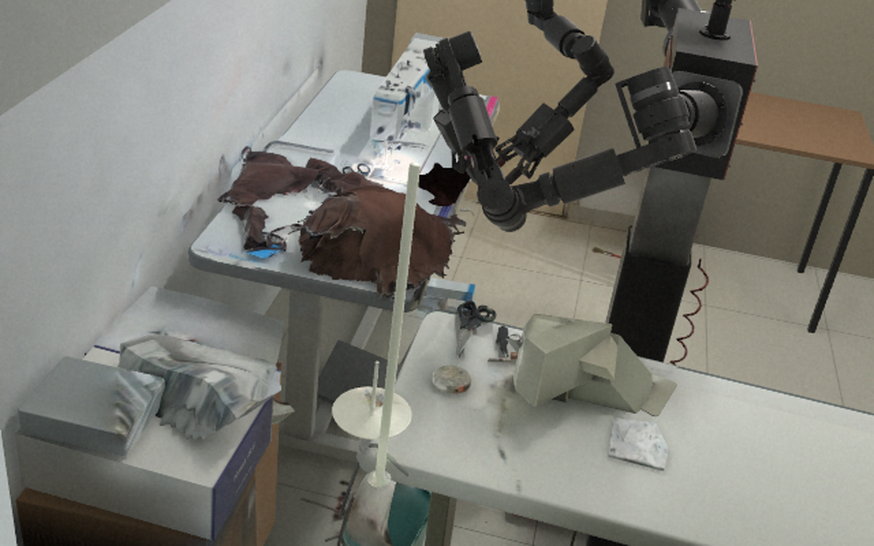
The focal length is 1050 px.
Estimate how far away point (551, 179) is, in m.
1.978
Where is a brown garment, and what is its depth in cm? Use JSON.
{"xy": [337, 219], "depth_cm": 230.7}
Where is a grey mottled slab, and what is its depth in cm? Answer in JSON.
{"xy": [642, 437], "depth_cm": 195.2}
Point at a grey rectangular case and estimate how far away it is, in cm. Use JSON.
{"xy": [100, 393], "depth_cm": 196.2}
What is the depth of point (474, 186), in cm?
429.4
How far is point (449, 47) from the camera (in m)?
2.040
